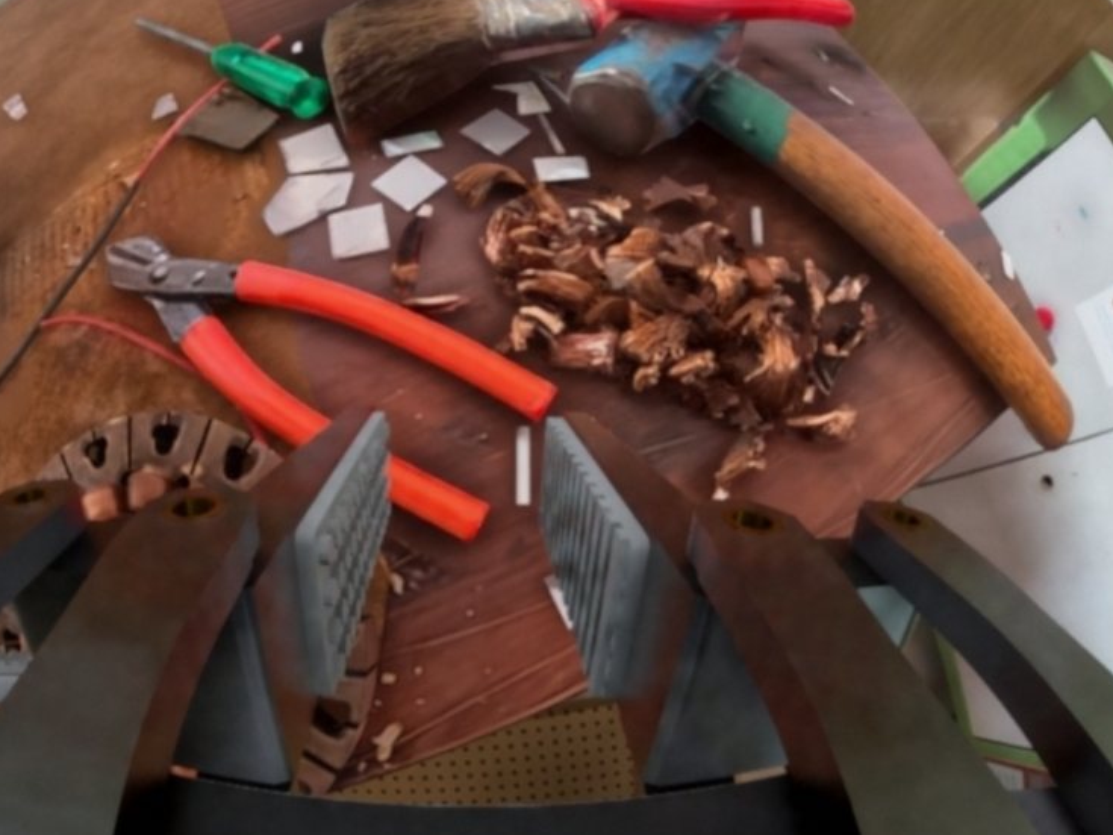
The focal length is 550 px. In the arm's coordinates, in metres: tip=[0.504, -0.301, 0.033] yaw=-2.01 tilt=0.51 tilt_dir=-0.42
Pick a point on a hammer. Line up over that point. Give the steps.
Hammer: at (656, 88)
Going straight down, the gripper lands at: (465, 500)
Gap right in the image ≈ 0.060 m
Gap up in the image ≈ 0.136 m
Image right, in the arm's axes = (cos(yaw), sin(yaw)) = (cos(-2.01), sin(-2.01)) = (-0.425, -0.905)
Image up, in the arm's axes = (-sin(yaw), cos(yaw)) = (0.905, -0.425)
Move = gap right × image right + gap up × image up = 0.060 × (-0.425, -0.905) + 0.136 × (0.905, -0.425) = (0.098, -0.112) m
Target = tip + move = (0.504, -0.301) + (0.098, -0.112) = (0.602, -0.413) m
Length of the move = √(0.098² + (-0.112)²) = 0.149 m
Lined up before the move (within 0.02 m)? 0.149 ≥ 0.02, so no
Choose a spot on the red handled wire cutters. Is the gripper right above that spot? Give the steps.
Red handled wire cutters: at (203, 337)
Going straight down, the gripper lands at: (465, 500)
Gap right in the image ≈ -0.082 m
Gap up in the image ≈ 0.047 m
Image right, in the arm's axes = (cos(yaw), sin(yaw)) = (cos(-2.01), sin(-2.01)) = (-0.425, -0.905)
Image up, in the arm's axes = (-sin(yaw), cos(yaw)) = (0.905, -0.425)
Move = gap right × image right + gap up × image up = -0.082 × (-0.425, -0.905) + 0.047 × (0.905, -0.425) = (0.077, 0.054) m
Target = tip + move = (0.504, -0.301) + (0.077, 0.054) = (0.581, -0.247) m
Length of the move = √(0.077² + 0.054²) = 0.094 m
Lined up (within 0.02 m)? 0.094 ≥ 0.02, so no
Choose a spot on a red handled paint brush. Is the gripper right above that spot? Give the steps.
Red handled paint brush: at (389, 40)
Going straight down, the gripper lands at: (465, 500)
Gap right in the image ≈ -0.034 m
Gap up in the image ≈ 0.169 m
Image right, in the arm's axes = (cos(yaw), sin(yaw)) = (cos(-2.01), sin(-2.01)) = (-0.425, -0.905)
Image up, in the arm's axes = (-sin(yaw), cos(yaw)) = (0.905, -0.425)
Move = gap right × image right + gap up × image up = -0.034 × (-0.425, -0.905) + 0.169 × (0.905, -0.425) = (0.167, -0.041) m
Target = tip + move = (0.504, -0.301) + (0.167, -0.041) = (0.671, -0.342) m
Length of the move = √(0.167² + (-0.041)²) = 0.172 m
Lined up (within 0.02 m)? 0.172 ≥ 0.02, so no
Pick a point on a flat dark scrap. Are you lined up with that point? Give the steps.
Flat dark scrap: at (230, 120)
Going straight down, the gripper lands at: (465, 500)
Gap right in the image ≈ -0.101 m
Gap up in the image ≈ 0.151 m
Image right, in the arm's axes = (cos(yaw), sin(yaw)) = (cos(-2.01), sin(-2.01)) = (-0.425, -0.905)
Image up, in the arm's axes = (-sin(yaw), cos(yaw)) = (0.905, -0.425)
Move = gap right × image right + gap up × image up = -0.101 × (-0.425, -0.905) + 0.151 × (0.905, -0.425) = (0.180, 0.027) m
Target = tip + move = (0.504, -0.301) + (0.180, 0.027) = (0.684, -0.274) m
Length of the move = √(0.180² + 0.027²) = 0.182 m
Lined up (within 0.02 m)? 0.182 ≥ 0.02, so no
